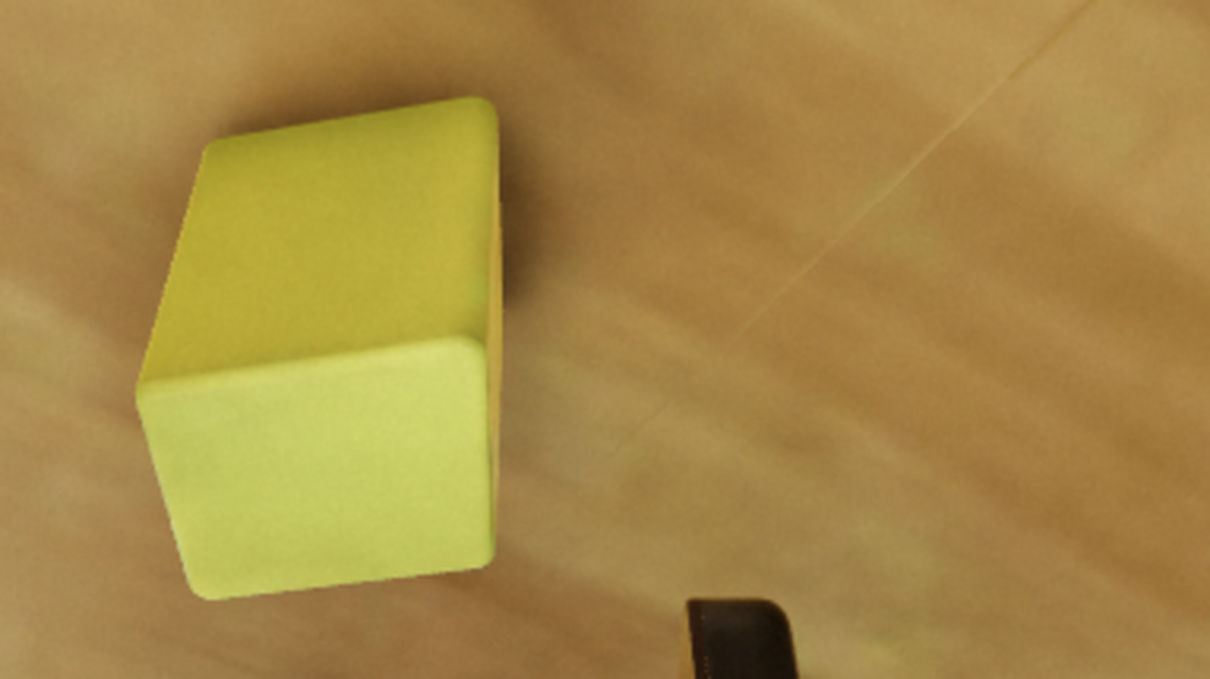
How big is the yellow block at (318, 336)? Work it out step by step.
True size ≈ 4.3 cm
Edge pixels: (313, 123), (326, 587)
Apparent size = √((326 - 313)² + (587 - 123)²) = 464 px
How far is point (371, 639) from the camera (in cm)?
20.0
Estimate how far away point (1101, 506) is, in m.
0.183
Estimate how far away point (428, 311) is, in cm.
12.1
